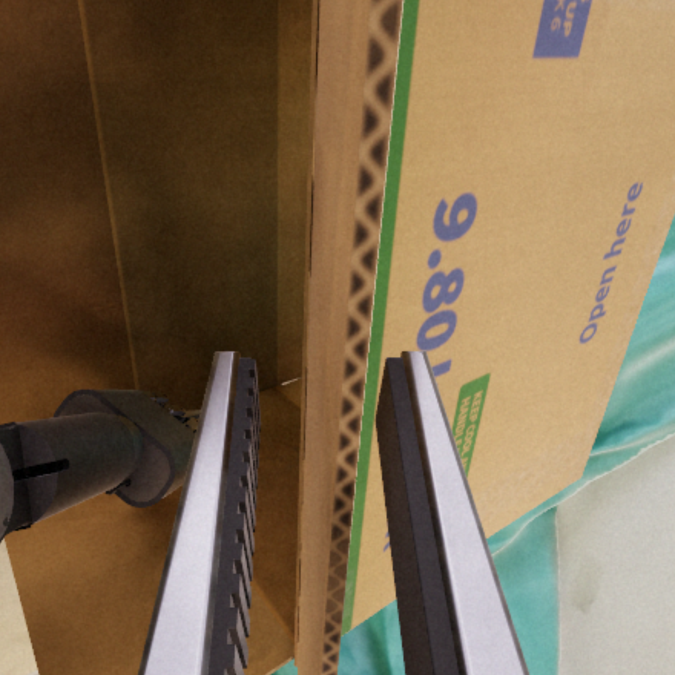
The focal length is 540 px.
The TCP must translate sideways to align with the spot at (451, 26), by 0.054 m to the right.
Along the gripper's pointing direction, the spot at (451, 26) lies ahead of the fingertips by 0.162 m.
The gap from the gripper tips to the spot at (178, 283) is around 0.427 m.
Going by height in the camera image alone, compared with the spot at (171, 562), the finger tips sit higher.
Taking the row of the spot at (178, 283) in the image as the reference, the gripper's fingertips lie below it.
